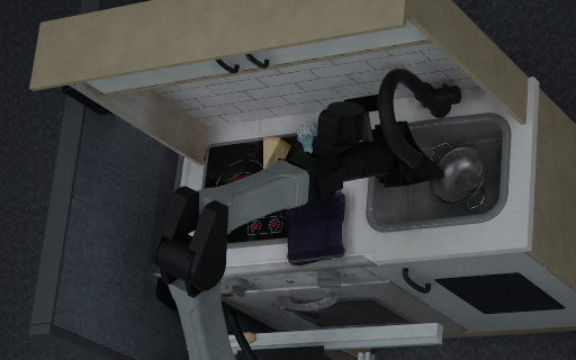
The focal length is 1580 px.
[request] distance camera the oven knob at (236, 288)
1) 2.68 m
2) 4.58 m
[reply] 1
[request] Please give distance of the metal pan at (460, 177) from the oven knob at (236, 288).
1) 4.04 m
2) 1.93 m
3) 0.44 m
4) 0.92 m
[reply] 3
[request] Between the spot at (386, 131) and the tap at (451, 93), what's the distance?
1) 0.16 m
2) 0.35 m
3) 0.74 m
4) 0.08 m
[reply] 1
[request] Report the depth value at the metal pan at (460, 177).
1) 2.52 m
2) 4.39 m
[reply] 1
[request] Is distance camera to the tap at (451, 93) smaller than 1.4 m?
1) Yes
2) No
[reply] 2
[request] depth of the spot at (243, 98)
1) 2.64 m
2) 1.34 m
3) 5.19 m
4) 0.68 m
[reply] 1
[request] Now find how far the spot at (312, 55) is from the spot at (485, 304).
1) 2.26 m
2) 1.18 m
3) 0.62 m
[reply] 3
